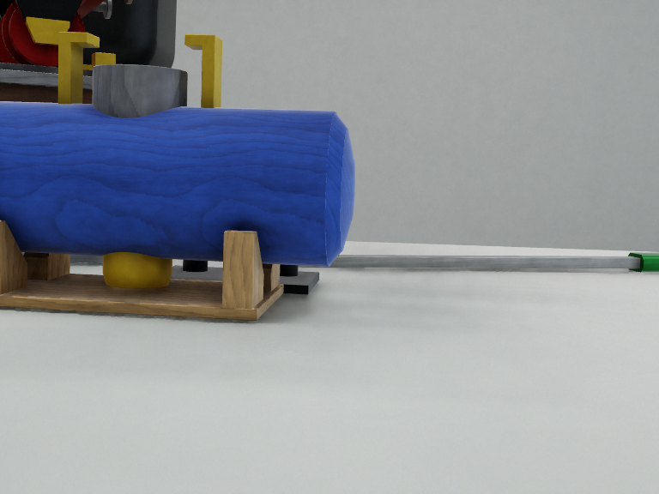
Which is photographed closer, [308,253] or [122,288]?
[308,253]

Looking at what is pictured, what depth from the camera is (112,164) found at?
321mm

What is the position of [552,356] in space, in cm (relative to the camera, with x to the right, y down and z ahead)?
(7.6, 3.8, 28.1)

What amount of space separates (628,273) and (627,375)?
0.303 metres

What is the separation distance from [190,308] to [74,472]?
0.530 ft

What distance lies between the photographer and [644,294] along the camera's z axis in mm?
442

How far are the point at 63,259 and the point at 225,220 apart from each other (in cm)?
11.1

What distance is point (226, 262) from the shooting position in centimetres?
31.7

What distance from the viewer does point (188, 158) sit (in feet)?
1.048

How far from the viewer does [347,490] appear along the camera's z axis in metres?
0.156

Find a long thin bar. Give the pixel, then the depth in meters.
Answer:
(473, 262), 0.522 meters

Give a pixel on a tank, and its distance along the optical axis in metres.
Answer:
(51, 188), 0.324 metres

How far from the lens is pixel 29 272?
0.373m

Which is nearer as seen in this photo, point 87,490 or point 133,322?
point 87,490

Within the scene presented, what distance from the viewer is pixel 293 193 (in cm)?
31.5

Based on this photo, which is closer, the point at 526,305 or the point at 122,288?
the point at 122,288

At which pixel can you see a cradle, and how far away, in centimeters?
[202,283], 38.1 centimeters

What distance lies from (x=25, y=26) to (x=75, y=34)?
0.143 m

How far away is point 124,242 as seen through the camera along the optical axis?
33.4 centimetres

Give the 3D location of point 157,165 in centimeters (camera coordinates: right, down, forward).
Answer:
(-6.8, -3.2, 32.0)
